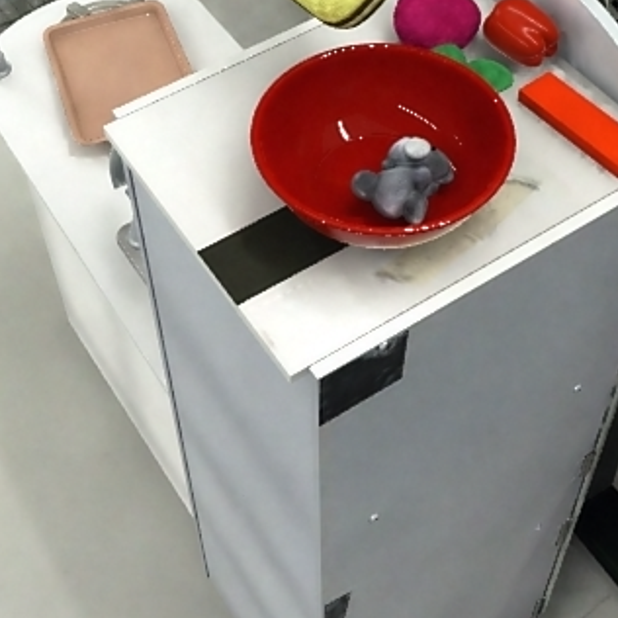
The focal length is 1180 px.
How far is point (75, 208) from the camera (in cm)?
124.7
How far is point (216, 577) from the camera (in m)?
1.34
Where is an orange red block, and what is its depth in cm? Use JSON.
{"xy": [552, 102], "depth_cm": 78.4}
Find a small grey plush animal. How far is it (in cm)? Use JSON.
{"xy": [394, 200], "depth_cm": 72.0}
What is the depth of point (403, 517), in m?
0.89
